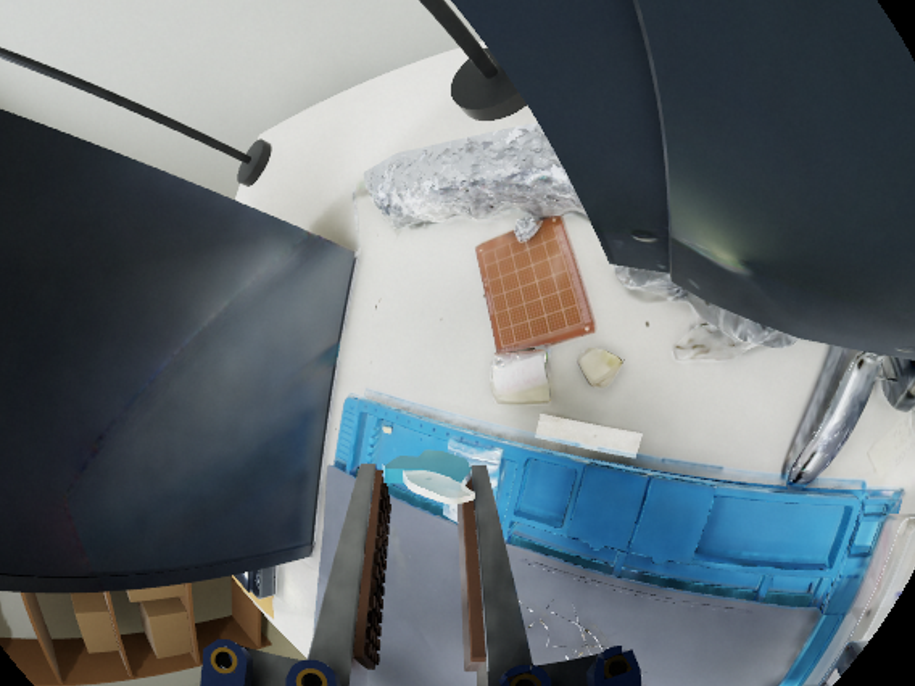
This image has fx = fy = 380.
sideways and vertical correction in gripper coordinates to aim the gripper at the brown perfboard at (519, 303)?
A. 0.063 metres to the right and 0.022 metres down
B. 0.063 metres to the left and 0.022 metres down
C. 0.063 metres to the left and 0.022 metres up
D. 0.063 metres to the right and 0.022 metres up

A

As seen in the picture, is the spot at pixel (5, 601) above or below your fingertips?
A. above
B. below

B

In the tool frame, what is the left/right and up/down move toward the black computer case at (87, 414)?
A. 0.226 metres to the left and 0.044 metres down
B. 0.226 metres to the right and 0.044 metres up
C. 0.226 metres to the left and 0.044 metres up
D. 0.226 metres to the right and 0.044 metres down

A

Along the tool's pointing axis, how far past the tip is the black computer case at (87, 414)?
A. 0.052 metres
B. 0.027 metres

A

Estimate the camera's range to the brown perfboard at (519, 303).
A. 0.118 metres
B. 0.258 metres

B

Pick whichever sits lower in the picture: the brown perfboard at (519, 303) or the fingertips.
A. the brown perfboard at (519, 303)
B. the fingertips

B

